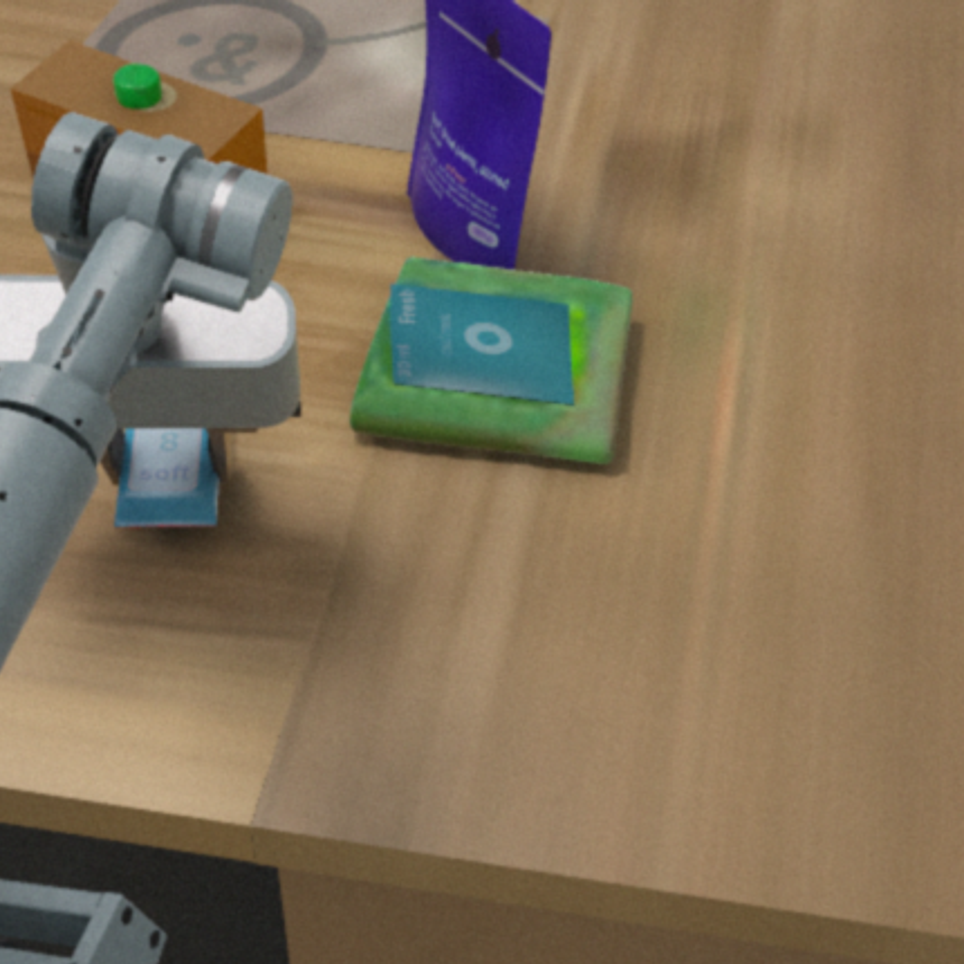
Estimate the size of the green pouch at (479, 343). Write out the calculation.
Actual span ≈ 11.3 cm
Opposite edges: (390, 333), (571, 354)
Apparent span = √((571 − 390)² + (354 − 333)²) = 182 px
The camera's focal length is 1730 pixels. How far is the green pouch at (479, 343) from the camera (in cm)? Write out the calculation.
Distance from the camera = focal length × actual span ÷ apparent span = 1730 × 11.3 ÷ 182 = 107.4 cm
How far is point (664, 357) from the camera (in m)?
1.127
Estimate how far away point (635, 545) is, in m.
1.021
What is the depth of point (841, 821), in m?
0.913
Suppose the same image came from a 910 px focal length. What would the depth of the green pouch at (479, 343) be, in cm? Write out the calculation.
Distance from the camera = focal length × actual span ÷ apparent span = 910 × 11.3 ÷ 182 = 56.5 cm
